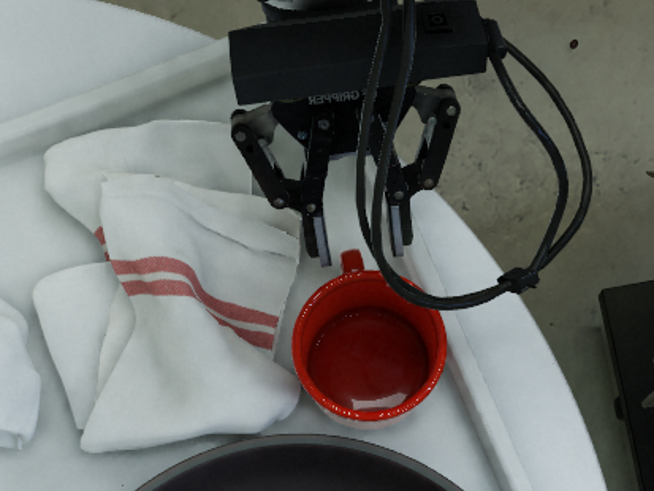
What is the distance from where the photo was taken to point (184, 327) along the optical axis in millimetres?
992

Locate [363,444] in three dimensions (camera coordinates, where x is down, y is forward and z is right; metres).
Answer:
(0.119, 0.969, 0.022)

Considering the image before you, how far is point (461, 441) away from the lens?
1026 millimetres

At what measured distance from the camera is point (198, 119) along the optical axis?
42.63 inches

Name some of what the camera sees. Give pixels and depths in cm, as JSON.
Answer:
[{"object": "striped towel", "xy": [189, 254], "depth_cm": 102.2}, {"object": "red cup", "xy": [376, 377], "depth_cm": 103.3}]

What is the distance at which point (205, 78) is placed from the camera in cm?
108.0

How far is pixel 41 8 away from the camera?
3.643ft

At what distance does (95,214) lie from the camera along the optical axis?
1039mm

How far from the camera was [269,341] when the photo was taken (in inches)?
40.80

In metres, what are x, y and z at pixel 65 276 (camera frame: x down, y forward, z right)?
(0.020, 1.047, -0.166)

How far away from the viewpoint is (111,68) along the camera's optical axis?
1.099 metres
